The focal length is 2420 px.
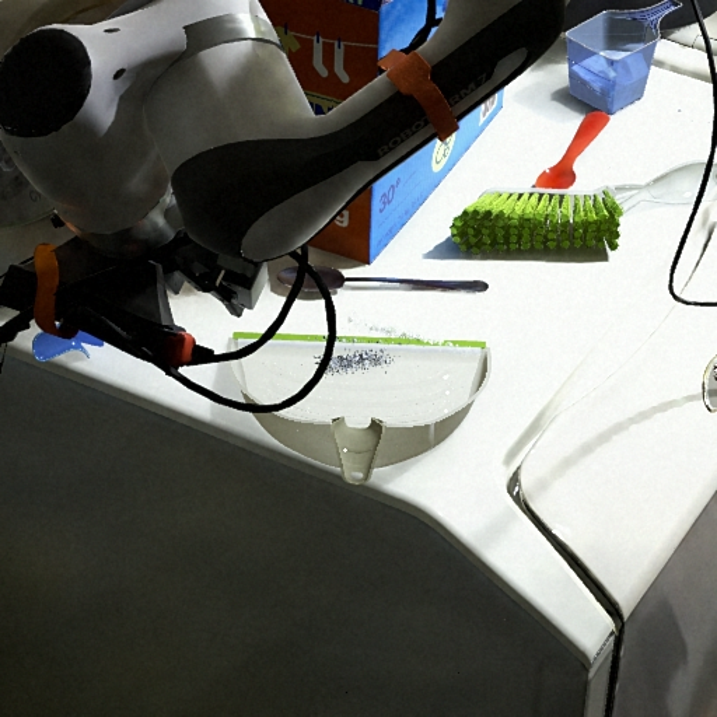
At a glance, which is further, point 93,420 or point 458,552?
point 93,420

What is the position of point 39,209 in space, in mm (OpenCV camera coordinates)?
(-264, -123, 1998)

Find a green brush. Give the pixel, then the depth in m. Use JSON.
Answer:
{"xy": [681, 184], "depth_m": 2.131}

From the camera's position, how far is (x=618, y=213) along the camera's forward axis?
202.6 centimetres

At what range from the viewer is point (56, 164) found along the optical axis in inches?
56.85

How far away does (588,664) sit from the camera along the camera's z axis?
5.862 feet

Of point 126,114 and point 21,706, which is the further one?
point 21,706

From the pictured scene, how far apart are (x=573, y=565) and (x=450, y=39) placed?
0.548 m

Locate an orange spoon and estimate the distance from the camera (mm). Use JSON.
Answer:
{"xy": [552, 177], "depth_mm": 2140}

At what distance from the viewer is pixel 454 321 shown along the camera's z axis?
1.970m

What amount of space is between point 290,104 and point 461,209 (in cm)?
67.3

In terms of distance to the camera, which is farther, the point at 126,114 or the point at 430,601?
the point at 430,601

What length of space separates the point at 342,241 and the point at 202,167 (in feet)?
2.002

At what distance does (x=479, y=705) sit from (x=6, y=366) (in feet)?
1.520

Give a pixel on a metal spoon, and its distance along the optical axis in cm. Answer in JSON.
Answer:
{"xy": [329, 273], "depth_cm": 201.1}

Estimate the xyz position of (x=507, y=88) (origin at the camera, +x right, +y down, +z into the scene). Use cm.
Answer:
(14.0, -25.3, 226.3)

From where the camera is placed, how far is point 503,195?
6.747 feet

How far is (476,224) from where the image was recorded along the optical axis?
2.029 metres

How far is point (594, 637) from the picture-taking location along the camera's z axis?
1.795m

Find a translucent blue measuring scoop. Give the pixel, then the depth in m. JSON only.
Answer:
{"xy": [628, 55], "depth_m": 2.188}

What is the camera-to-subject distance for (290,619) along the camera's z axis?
6.324 ft
